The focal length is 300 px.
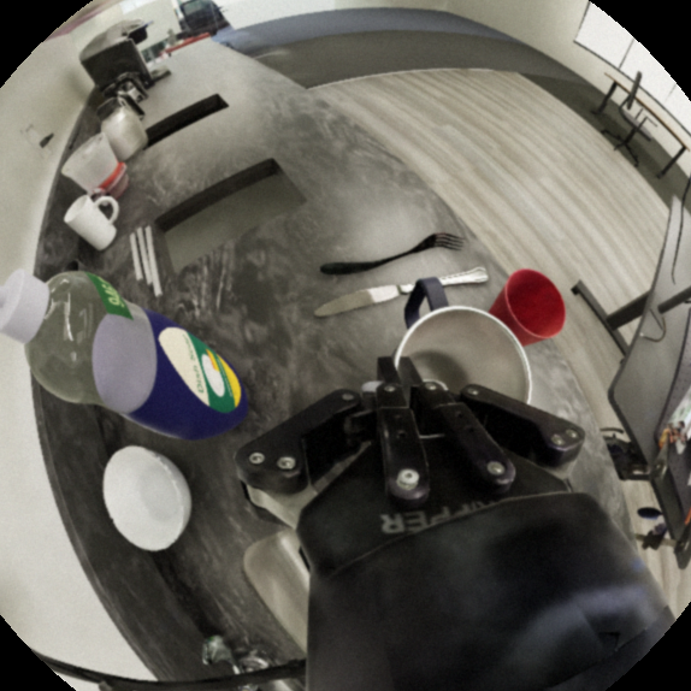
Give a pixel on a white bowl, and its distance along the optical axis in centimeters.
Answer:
(152,485), 27.4 centimeters

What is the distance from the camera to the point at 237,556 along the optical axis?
10.16 inches

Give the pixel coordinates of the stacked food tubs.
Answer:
(98,177)

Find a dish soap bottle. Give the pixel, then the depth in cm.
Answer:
[87, 348], 9.5 cm

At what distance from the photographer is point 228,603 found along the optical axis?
237mm

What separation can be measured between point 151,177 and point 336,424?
2.050ft

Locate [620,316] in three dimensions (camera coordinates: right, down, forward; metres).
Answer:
(1.430, -0.162, 1.067)

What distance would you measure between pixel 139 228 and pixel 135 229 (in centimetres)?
1.9

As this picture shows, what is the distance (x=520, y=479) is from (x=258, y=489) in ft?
0.26

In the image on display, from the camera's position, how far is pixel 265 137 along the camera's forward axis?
45.5 centimetres

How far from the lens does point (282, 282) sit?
35.5 cm

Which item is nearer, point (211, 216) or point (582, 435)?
point (582, 435)

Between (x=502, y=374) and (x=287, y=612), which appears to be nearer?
(x=502, y=374)

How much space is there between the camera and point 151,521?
25.2 centimetres

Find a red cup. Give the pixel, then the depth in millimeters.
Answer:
(520,303), 313 millimeters

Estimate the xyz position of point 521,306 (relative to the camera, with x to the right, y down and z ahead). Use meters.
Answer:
(0.214, -0.048, 0.314)

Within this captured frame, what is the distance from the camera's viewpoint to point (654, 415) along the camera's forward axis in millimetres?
322

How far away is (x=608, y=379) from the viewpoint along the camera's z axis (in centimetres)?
116.2

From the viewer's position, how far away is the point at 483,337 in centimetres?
18.8

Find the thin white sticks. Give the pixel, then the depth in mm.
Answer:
(149, 273), 360 mm

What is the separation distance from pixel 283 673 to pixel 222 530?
9.16 inches

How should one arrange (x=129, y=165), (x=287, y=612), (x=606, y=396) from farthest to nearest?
(x=606, y=396) > (x=129, y=165) > (x=287, y=612)
